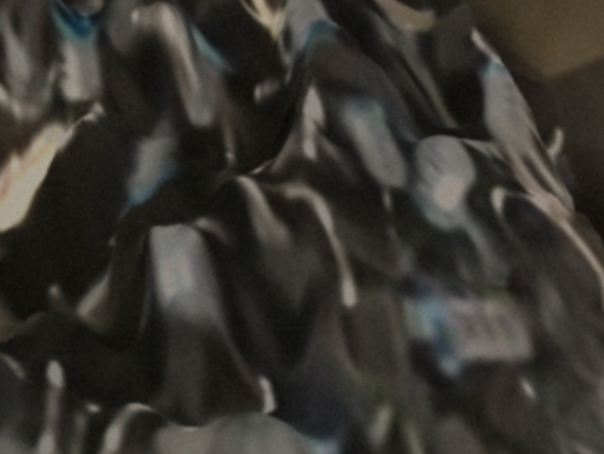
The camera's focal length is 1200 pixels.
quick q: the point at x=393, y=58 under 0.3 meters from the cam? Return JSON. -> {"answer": false}
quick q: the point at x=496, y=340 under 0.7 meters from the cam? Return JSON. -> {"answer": true}
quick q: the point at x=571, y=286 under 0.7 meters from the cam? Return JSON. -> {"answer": true}
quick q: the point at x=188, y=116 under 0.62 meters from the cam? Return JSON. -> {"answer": true}
